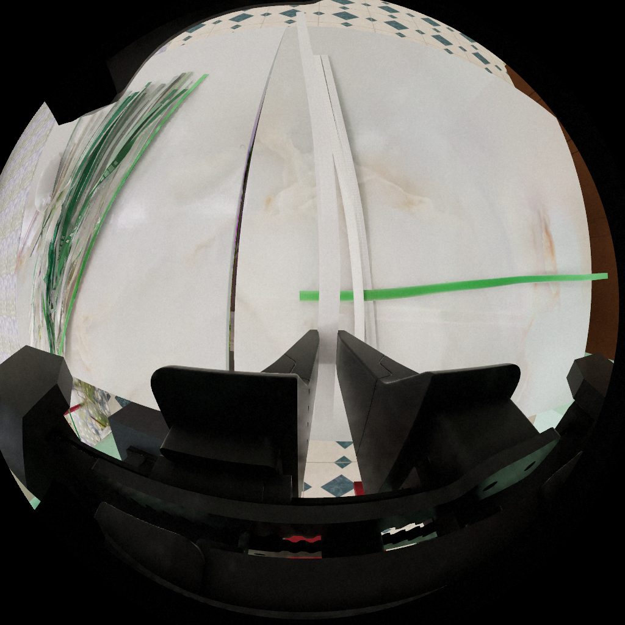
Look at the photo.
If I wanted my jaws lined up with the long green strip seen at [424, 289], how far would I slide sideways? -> 10.6 cm to the right.
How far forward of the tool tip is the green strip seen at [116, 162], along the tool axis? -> 13.4 cm.
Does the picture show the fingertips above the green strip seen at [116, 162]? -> No.
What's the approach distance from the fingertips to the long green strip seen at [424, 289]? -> 10.4 cm.
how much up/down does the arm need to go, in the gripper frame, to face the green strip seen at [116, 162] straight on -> 15.9 cm up.
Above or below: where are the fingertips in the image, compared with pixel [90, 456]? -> Above.
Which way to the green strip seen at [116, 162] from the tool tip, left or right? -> Left.
